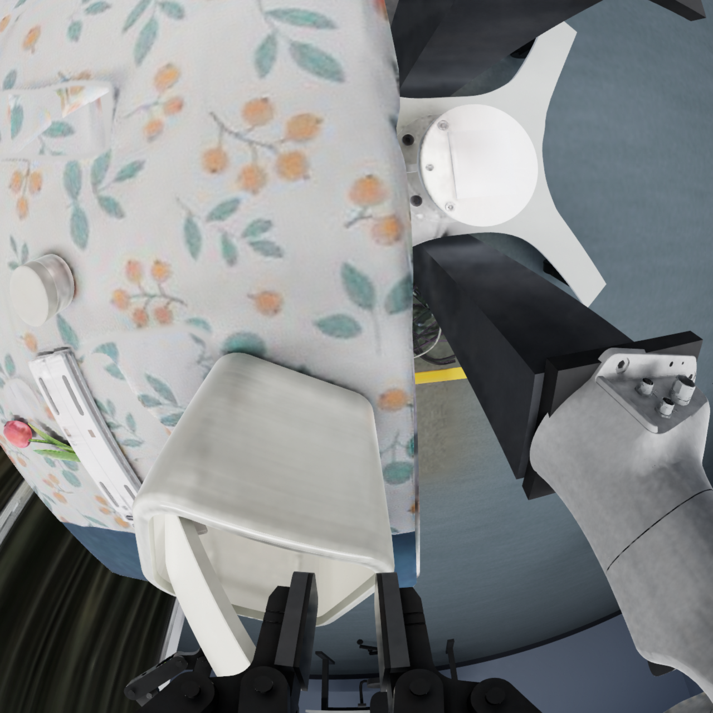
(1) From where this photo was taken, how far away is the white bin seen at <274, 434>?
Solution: about 19.8 cm
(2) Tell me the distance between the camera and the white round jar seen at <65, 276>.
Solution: about 21.2 cm
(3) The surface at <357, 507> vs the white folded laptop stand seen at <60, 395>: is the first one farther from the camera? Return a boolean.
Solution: false
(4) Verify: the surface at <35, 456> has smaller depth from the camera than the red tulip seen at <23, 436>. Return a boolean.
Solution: false
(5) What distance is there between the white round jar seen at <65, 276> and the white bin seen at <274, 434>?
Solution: about 22.0 cm
